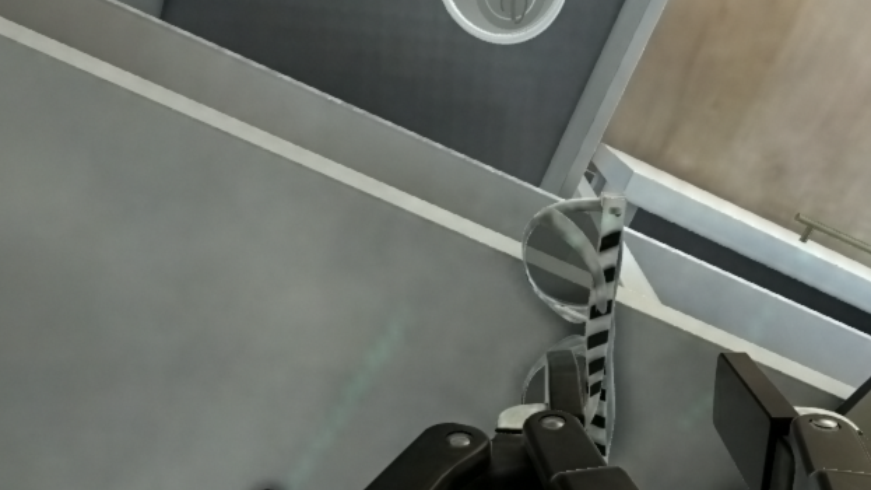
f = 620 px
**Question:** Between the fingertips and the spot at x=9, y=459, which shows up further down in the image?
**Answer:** The spot at x=9, y=459

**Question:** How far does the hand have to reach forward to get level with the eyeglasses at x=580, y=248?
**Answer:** Roughly 3 inches

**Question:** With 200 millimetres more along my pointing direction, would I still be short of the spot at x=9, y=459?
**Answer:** No

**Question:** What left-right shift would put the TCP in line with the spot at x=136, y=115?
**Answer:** Left 7 inches

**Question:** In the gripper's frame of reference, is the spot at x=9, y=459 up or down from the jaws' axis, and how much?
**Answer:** Down 4 inches

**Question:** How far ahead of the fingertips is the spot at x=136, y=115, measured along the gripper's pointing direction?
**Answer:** Roughly 4 inches

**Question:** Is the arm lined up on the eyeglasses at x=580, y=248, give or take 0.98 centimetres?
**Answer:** No

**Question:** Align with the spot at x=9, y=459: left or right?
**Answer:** Left

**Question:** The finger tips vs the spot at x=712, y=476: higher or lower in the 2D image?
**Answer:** Higher

